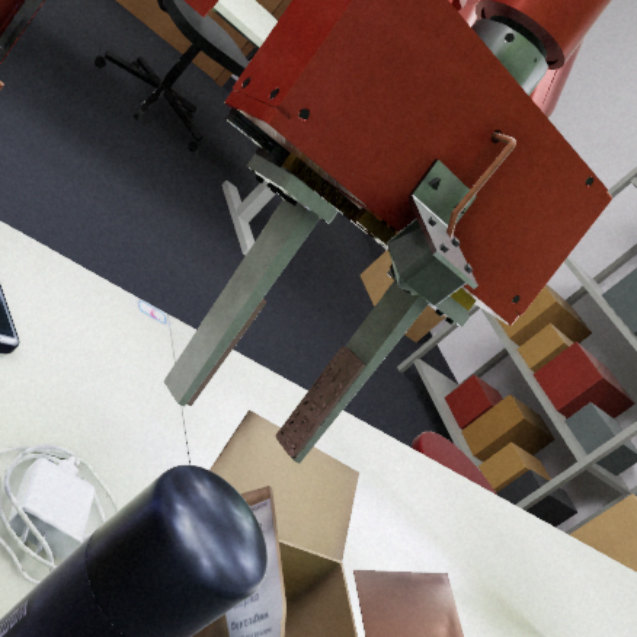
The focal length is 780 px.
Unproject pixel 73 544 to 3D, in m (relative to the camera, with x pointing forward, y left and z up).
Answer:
(0.517, 0.168, -0.155)

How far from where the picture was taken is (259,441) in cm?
48.2

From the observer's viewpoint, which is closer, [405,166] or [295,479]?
[405,166]

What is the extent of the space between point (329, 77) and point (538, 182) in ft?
0.372

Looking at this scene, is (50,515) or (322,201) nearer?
(322,201)

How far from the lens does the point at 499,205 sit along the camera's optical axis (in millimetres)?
335

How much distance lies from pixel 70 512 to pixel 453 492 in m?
0.750

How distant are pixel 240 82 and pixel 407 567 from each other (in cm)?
72.0

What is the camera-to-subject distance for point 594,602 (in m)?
1.296

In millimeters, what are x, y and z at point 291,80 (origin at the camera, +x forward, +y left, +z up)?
(272, 10, 82)

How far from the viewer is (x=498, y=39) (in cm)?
31.5

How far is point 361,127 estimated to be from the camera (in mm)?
289

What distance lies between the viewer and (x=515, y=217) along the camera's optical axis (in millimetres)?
342

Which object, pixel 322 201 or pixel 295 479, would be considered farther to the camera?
pixel 295 479

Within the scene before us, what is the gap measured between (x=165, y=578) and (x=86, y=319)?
0.510 m

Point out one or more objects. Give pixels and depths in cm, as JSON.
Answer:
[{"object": "coiled charger cable", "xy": [48, 447], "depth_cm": 57.3}]

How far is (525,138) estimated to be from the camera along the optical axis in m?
0.327

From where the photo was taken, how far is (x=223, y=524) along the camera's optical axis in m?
0.308
